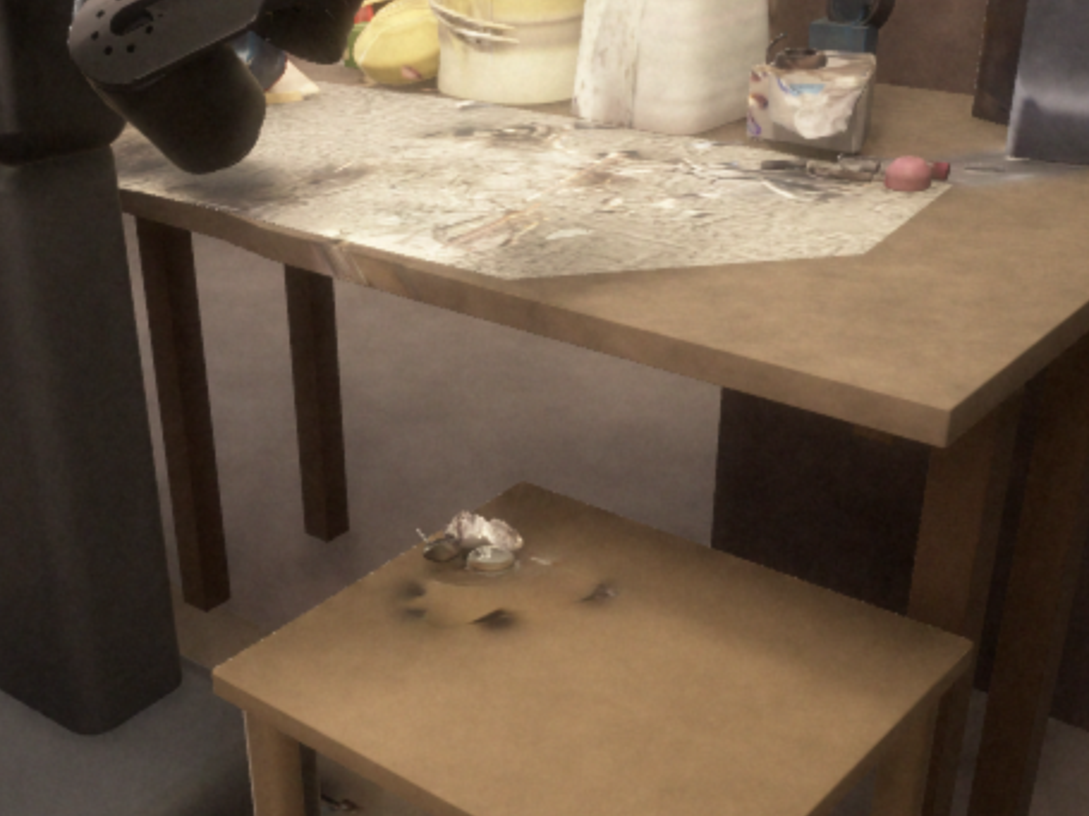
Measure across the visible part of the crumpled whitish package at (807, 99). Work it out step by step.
Physical span ≈ 11.8 cm
Opposite edges: (749, 95), (873, 104)
Apparent span = sqrt((873 - 749)^2 + (104 - 95)^2) = 124 px
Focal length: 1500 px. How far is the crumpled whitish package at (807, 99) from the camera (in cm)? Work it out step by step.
Depth = focal length * physical span / apparent span = 1500 * 11.8 / 124 = 142.7 cm
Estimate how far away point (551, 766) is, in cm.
104.7
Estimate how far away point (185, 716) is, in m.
1.507
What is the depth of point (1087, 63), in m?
1.323
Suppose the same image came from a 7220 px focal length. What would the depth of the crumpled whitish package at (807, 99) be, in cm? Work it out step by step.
Depth = focal length * physical span / apparent span = 7220 * 11.8 / 124 = 687.1 cm
